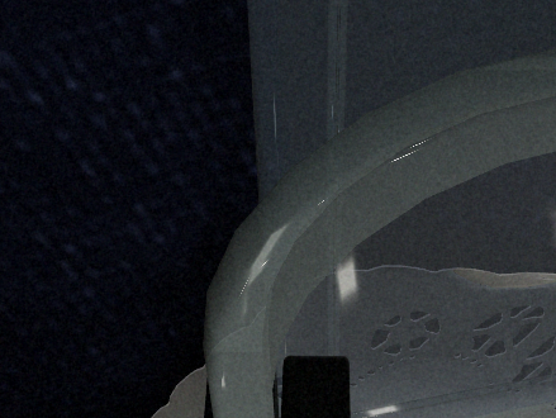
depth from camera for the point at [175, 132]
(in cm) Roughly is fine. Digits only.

13

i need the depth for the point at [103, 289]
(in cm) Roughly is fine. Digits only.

14

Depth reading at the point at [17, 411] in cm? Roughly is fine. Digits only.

16

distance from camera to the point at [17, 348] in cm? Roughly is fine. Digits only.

15

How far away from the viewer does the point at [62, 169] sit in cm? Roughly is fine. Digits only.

13

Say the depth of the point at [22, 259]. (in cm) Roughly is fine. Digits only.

14

